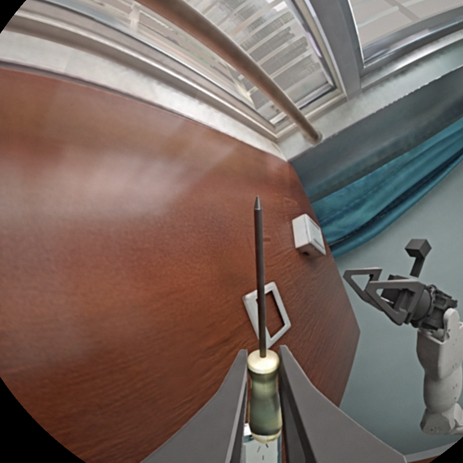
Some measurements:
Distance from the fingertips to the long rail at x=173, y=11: 34.1 centimetres.
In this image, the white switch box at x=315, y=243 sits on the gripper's right.
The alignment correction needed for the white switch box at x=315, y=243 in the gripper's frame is 13.2 centimetres right and 10.7 centimetres down.
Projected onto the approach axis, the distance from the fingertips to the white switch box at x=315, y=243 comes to 38.0 centimetres.
